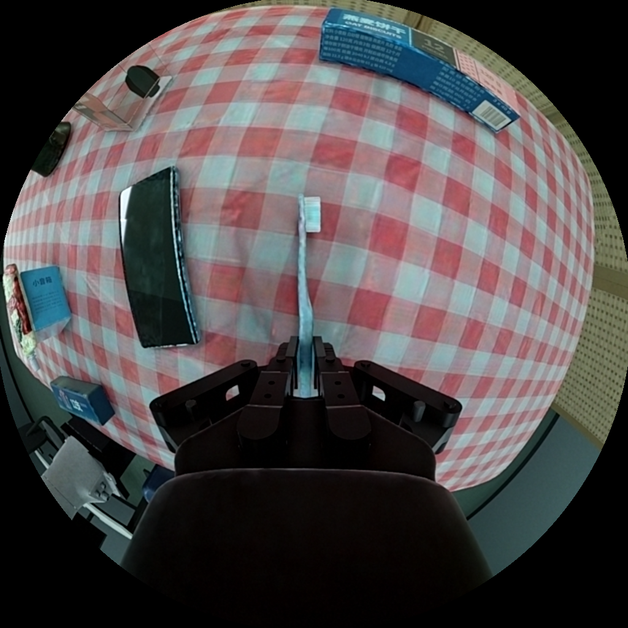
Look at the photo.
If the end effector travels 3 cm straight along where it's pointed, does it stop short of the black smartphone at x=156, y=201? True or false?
False
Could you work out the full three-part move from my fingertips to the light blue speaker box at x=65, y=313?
32.5 cm to the left / 2.6 cm up / 1.8 cm forward
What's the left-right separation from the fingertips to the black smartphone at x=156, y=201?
13.0 cm to the left
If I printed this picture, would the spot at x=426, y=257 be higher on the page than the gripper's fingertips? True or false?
True
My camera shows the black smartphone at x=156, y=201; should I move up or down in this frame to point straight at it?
Up
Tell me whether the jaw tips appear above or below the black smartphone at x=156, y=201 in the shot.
Below
